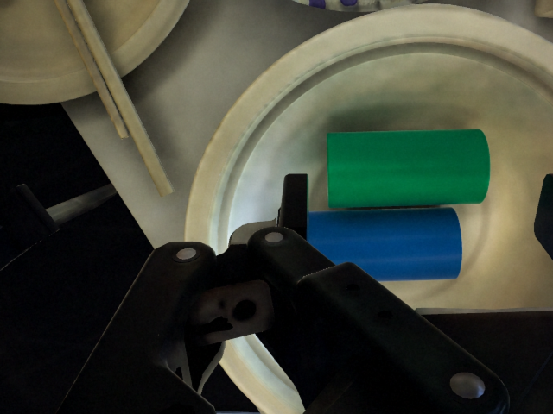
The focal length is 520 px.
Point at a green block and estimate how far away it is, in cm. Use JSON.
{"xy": [372, 159], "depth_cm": 18.8}
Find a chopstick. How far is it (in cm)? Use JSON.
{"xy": [145, 151], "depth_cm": 19.9}
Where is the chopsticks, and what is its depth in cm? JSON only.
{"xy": [98, 86], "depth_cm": 19.3}
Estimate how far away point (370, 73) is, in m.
0.179
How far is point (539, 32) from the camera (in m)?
0.213
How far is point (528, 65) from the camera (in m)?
0.161
